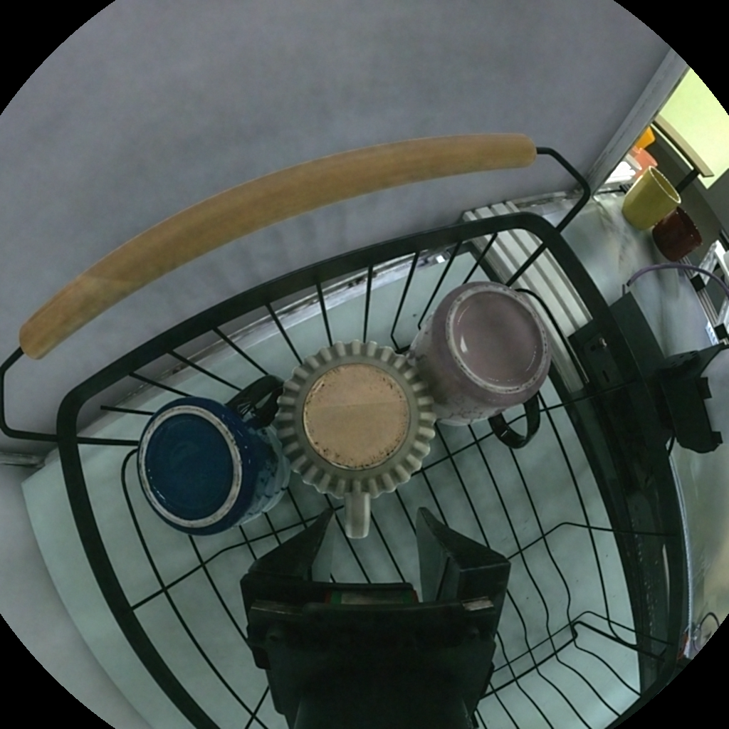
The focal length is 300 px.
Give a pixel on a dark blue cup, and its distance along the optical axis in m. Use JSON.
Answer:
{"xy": [186, 485], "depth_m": 0.141}

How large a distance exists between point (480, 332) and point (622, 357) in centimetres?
9.0

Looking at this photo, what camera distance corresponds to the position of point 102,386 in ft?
0.383

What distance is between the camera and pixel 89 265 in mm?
139

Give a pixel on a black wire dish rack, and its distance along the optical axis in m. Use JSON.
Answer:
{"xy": [245, 212], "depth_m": 0.085}

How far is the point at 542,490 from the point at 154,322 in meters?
0.408

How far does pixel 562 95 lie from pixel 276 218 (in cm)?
33.2

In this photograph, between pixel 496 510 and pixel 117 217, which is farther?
pixel 496 510

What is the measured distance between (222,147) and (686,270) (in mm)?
816

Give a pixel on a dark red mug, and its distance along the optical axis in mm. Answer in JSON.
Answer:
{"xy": [667, 235], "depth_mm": 327}

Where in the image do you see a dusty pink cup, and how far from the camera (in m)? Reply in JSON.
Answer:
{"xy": [490, 327], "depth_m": 0.173}

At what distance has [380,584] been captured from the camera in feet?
0.274

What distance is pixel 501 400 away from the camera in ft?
0.522

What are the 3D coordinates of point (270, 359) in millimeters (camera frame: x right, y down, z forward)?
(-88, -4, 276)

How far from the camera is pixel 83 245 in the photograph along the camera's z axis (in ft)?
0.407

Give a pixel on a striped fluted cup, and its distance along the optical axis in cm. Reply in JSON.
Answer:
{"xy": [370, 406], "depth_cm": 16.4}

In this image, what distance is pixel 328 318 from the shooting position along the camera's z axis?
0.948ft

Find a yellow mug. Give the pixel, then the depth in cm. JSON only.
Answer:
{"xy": [646, 208], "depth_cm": 31.0}

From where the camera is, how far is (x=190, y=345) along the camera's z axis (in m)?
0.302

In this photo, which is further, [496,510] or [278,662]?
[496,510]

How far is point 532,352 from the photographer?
170 millimetres

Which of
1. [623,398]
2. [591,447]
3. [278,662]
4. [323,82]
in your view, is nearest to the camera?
[278,662]

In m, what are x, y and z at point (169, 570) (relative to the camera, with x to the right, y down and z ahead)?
(-0.196, 0.208, 0.212)
